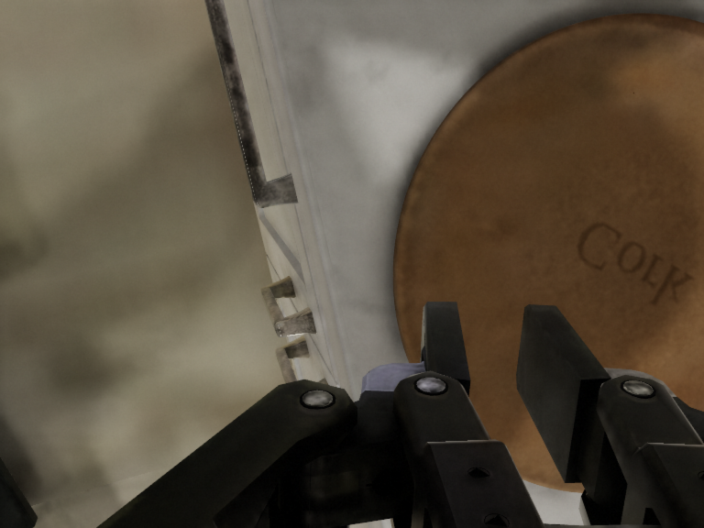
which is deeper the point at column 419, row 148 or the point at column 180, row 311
the point at column 180, row 311
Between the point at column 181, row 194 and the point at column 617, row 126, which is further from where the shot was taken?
the point at column 181, row 194
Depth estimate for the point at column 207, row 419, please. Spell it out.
one hundred twenty-four centimetres
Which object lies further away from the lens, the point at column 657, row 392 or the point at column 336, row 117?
the point at column 336, row 117
